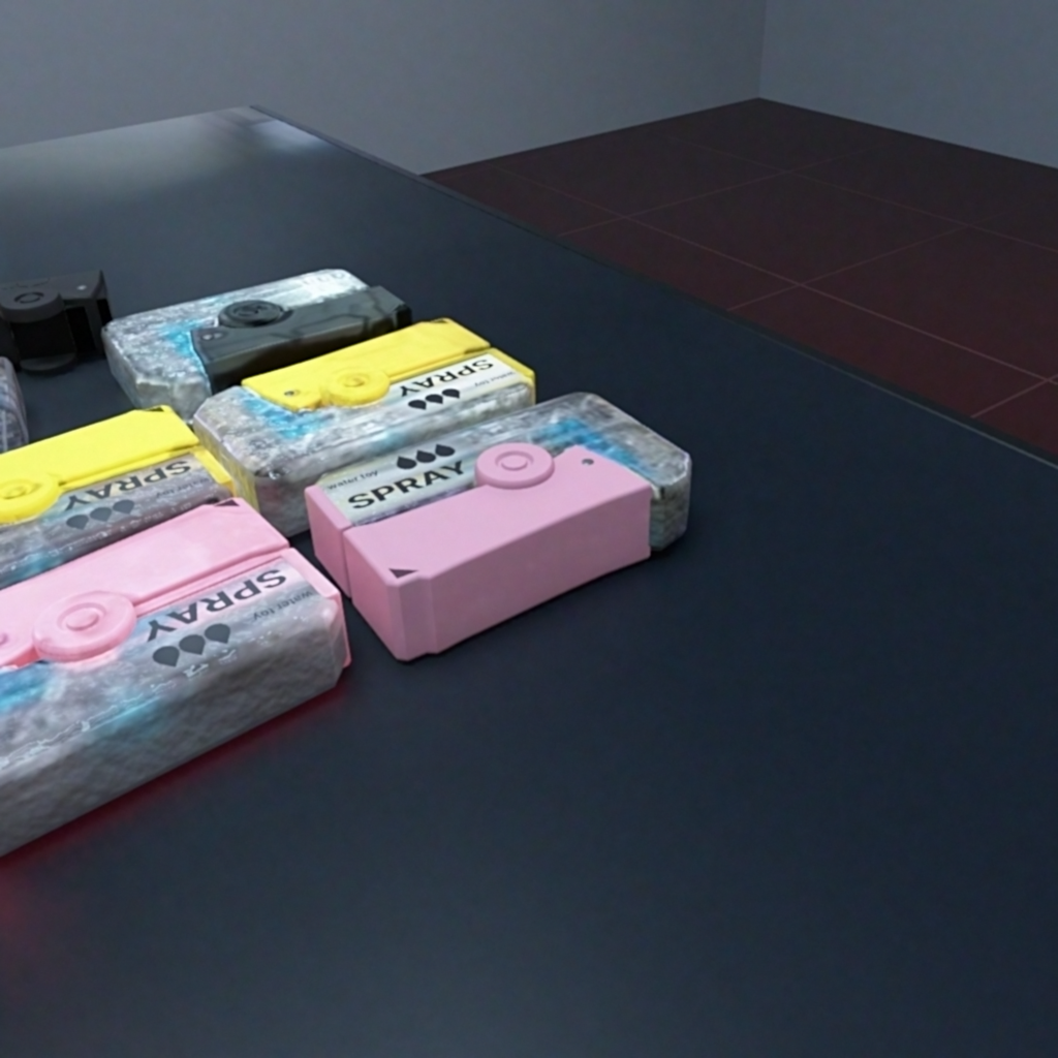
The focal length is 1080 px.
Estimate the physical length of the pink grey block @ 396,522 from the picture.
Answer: Best guess, 9.4 cm.
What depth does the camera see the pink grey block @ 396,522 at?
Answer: Around 25.5 cm.
